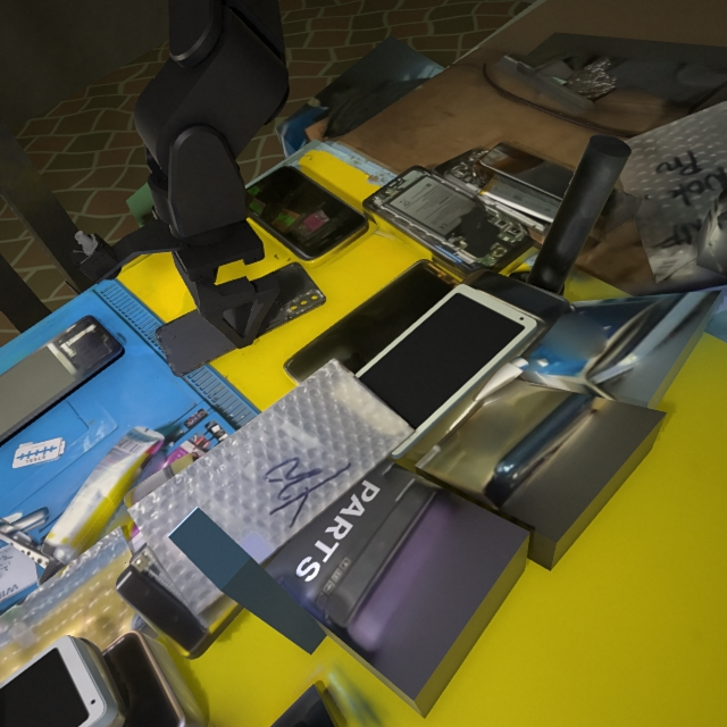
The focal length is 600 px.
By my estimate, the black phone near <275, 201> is 67.3 cm from the camera.
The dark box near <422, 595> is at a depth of 33.8 cm.
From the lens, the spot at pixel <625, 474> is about 40.8 cm away.
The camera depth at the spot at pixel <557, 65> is 75.4 cm.
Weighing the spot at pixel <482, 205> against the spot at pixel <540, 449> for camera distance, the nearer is the spot at pixel <540, 449>.
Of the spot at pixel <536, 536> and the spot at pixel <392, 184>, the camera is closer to the spot at pixel <536, 536>.
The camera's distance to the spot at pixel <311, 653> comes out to 39.0 cm.
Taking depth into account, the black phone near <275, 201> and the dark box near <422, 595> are 47.5 cm apart.
